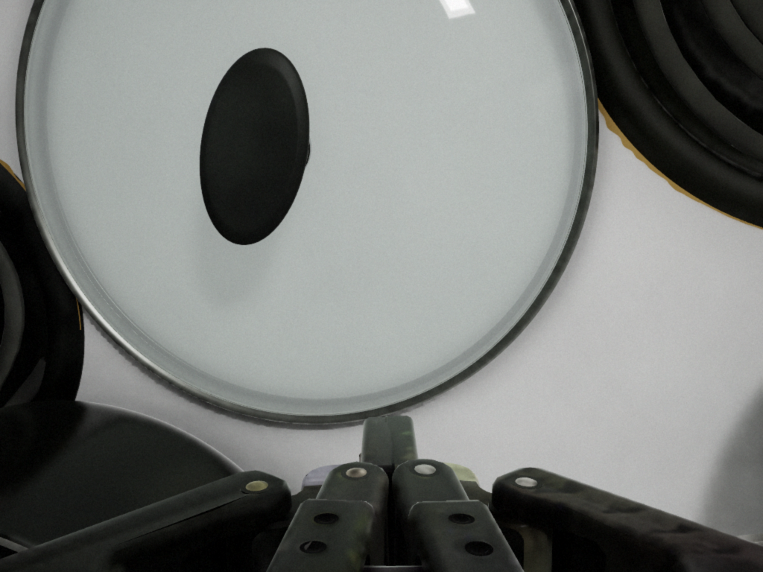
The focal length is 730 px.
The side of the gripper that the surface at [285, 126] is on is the left.
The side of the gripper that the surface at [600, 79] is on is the right.
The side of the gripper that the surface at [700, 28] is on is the right.
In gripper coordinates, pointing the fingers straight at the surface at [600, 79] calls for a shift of 3.1 in right and 4.2 in up.
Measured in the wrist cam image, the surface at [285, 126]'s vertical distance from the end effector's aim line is 3.4 in up.
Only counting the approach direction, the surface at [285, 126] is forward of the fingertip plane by 2.3 in.
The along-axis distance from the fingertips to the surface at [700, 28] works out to 5.2 in.
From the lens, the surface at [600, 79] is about 10.7 in away.
